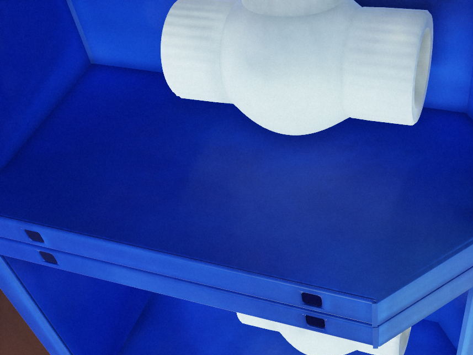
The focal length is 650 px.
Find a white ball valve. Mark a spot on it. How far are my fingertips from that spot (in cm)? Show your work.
Where the fingertips would meet: at (241, 273), depth ≈ 10.8 cm
White ball valve: at (317, 88), depth ≈ 16.3 cm
Ahead = object depth - fingertip depth = 16.3 - 10.8 = 5.5 cm
Right of the fingertips ≈ 1.5 cm
Down from the fingertips ≈ -4.1 cm
Total distance = √(ahead² + right² + down²) = √(5.5² + 1.5² + (-4.1)²) = 7.0 cm
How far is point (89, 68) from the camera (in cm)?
23.9
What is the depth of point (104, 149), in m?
0.209
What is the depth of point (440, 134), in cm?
19.7
